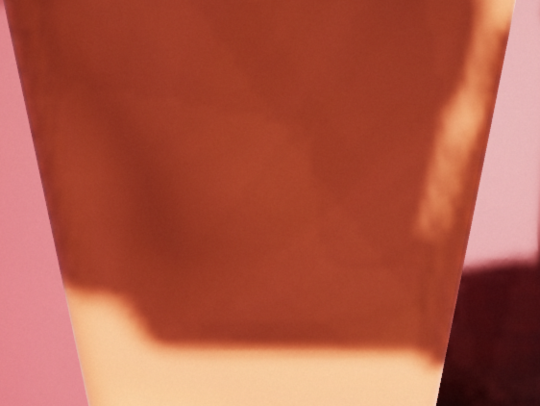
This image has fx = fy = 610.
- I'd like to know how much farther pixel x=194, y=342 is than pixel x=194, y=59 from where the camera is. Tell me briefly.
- Looks like 2.9 cm.
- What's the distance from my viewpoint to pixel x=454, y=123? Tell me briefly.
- It's roughly 9.3 cm from the lens.
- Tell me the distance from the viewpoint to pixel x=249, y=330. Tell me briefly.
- The camera is 11.5 cm from pixel x=249, y=330.
